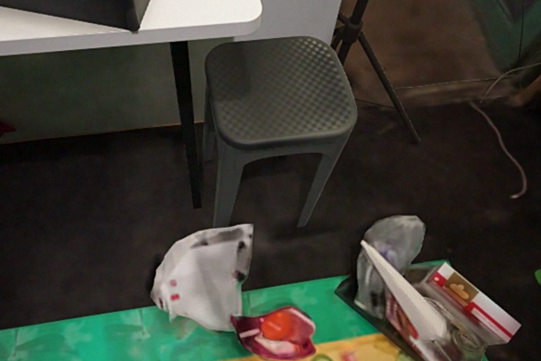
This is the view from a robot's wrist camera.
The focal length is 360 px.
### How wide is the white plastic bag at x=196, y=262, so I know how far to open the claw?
I'd estimate 213 mm.

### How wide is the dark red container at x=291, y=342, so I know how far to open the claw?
I'd estimate 115 mm.

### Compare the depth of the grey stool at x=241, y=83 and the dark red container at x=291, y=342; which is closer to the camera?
It looks like the grey stool is nearer.

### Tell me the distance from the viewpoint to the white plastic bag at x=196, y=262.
It's 860 mm away.

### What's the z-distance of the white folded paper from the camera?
858 mm or so.

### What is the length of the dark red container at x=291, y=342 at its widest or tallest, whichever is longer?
Roughly 187 mm.

